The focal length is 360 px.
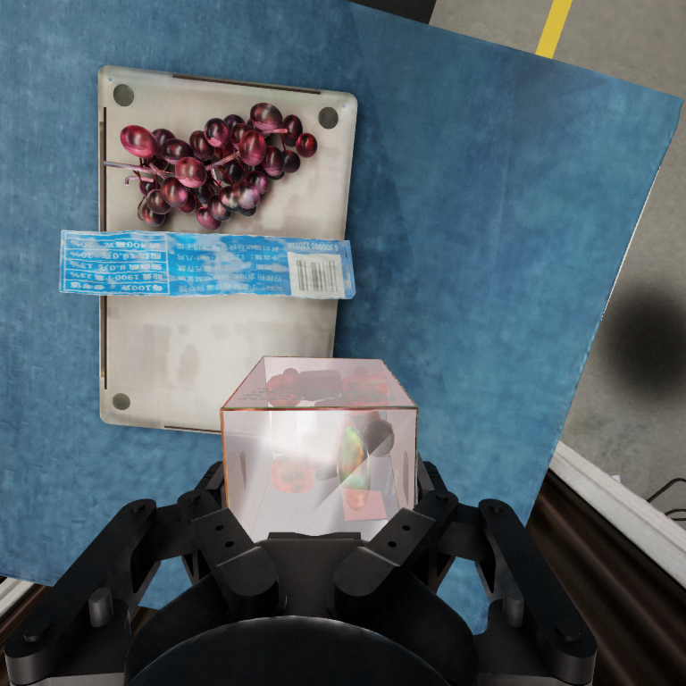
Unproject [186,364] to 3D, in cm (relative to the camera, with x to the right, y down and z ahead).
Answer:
(-14.0, 2.0, 32.1)

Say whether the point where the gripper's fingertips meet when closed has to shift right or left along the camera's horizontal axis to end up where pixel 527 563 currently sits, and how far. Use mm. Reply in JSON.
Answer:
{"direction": "right", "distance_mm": 64}

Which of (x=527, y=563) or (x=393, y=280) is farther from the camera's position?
(x=393, y=280)

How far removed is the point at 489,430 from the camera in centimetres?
34.3

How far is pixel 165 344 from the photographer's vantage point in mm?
318

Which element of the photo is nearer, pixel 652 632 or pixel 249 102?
pixel 249 102

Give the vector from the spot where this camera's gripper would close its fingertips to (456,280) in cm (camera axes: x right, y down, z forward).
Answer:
(11.1, -11.9, 13.2)

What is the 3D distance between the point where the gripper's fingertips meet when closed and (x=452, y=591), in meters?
0.292

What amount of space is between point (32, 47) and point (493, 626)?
0.470m

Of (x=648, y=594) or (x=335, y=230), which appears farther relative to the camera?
(x=648, y=594)

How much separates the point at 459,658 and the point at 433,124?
337mm

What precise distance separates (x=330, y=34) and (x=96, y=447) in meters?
0.420

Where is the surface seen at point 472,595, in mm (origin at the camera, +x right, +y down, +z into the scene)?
(133, 260, 371)

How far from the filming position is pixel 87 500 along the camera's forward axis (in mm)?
357

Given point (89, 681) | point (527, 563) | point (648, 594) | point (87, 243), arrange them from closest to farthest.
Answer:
point (89, 681), point (527, 563), point (87, 243), point (648, 594)

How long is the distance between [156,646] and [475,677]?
0.073m

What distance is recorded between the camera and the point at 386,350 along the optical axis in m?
0.331

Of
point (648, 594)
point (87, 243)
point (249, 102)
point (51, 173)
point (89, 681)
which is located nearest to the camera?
point (89, 681)

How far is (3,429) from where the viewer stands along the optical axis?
1.133 ft

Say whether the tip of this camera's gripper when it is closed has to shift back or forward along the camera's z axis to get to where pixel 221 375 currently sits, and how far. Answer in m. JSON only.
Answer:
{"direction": "forward", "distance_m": 0.135}

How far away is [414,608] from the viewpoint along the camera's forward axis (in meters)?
0.092

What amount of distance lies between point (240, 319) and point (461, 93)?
0.861ft

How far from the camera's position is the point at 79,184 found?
1.011 ft

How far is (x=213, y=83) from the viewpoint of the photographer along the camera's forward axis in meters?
0.286

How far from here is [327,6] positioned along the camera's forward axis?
28.4cm

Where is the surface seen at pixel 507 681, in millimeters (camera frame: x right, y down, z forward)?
(38, 78, 83)

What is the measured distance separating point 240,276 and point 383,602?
0.217 metres
